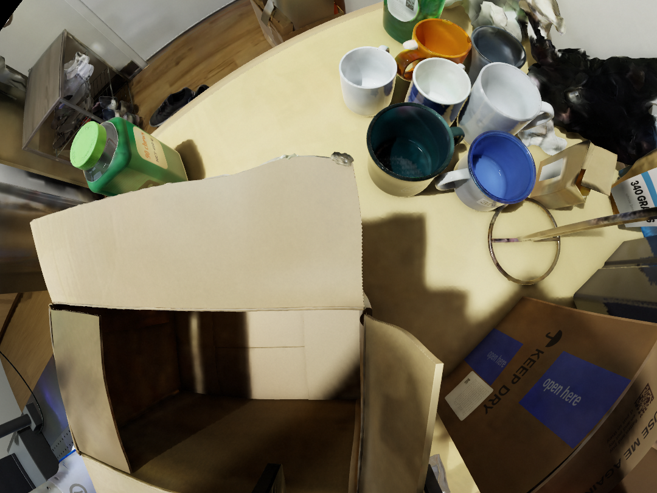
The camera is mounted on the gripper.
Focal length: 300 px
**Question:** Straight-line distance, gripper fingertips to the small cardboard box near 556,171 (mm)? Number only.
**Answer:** 444

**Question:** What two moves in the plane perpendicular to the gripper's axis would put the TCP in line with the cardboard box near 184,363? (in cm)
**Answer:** left by 27.8, down by 4.7

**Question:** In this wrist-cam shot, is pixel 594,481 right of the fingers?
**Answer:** yes

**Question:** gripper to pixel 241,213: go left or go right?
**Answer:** left

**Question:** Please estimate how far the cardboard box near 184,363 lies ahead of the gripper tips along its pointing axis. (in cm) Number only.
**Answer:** 28.9

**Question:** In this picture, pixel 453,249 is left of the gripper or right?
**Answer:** right

